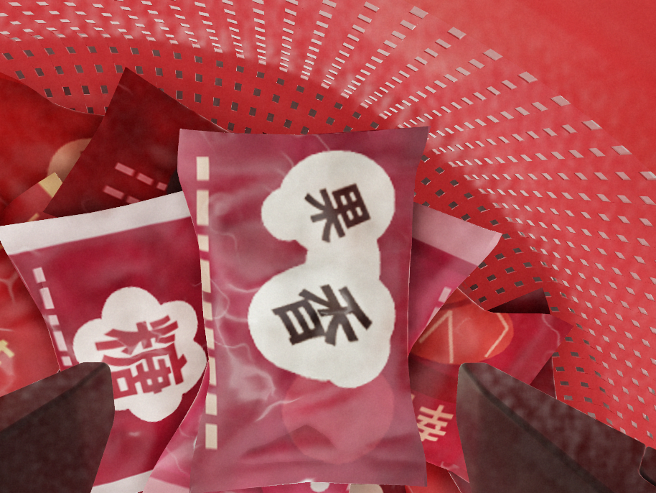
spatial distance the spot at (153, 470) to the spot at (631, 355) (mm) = 119
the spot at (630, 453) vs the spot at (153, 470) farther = spot at (153, 470)
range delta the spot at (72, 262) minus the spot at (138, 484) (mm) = -21
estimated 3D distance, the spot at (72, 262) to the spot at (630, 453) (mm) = 113
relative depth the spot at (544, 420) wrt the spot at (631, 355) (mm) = -79
